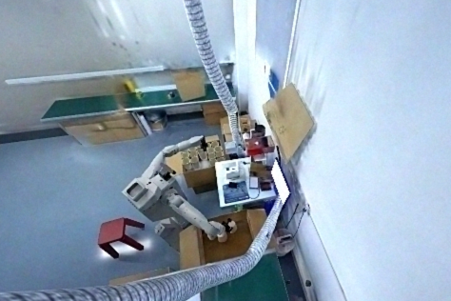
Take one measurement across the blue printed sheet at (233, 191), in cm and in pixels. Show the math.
Real span ≈ 28.4 cm
Edge pixels: (223, 194), (247, 189)
Span in the image = √((247 - 223)² + (194 - 189)²) = 25 px
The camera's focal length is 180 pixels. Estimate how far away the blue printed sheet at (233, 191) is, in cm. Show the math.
Distance = focal length × real span / span in the image = 180 × 28.4 / 25 = 204.5 cm
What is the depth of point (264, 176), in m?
2.233
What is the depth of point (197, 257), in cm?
180.7
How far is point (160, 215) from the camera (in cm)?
174.8
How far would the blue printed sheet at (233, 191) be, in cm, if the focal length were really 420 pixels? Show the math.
Distance = focal length × real span / span in the image = 420 × 28.4 / 25 = 477.1 cm
